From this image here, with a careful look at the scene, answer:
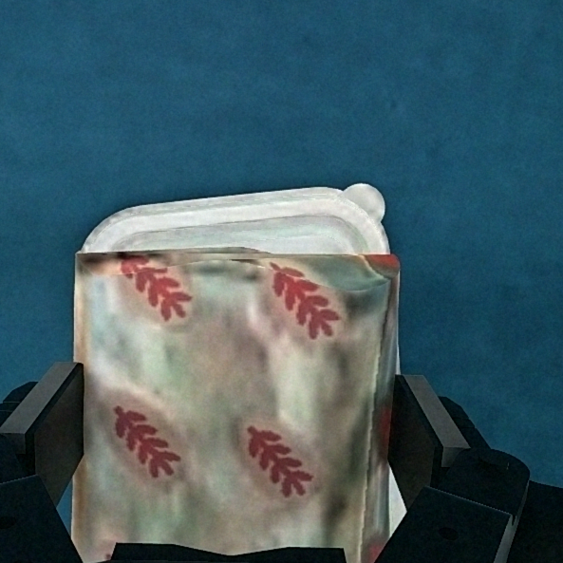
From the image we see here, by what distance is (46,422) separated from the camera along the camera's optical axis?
0.116 meters

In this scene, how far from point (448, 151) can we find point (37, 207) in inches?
6.35

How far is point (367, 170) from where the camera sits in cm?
24.0

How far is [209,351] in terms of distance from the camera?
13.3 cm

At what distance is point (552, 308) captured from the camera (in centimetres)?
25.7

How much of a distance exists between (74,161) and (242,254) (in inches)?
4.87

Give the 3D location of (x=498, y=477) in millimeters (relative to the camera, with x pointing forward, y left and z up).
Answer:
(102, -36, -32)

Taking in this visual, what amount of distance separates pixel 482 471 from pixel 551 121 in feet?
0.587

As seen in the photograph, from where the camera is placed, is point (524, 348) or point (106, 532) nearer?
point (106, 532)

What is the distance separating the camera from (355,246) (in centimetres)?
24.5

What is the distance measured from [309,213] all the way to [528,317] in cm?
10.4

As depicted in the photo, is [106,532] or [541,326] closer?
[106,532]

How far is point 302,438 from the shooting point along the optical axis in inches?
5.34

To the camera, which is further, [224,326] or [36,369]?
[36,369]

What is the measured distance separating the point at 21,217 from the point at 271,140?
101 mm

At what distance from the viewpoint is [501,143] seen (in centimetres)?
24.0

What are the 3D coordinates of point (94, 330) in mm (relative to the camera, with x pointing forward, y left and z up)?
(137, 41, -11)

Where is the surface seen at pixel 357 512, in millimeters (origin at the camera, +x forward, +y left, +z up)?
(144, -18, -53)

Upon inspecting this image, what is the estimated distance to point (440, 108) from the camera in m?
0.235

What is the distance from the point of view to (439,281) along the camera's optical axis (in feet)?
0.828

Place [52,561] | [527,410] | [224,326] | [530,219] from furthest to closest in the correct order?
[527,410], [530,219], [224,326], [52,561]

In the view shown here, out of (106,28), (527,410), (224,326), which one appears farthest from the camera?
(527,410)
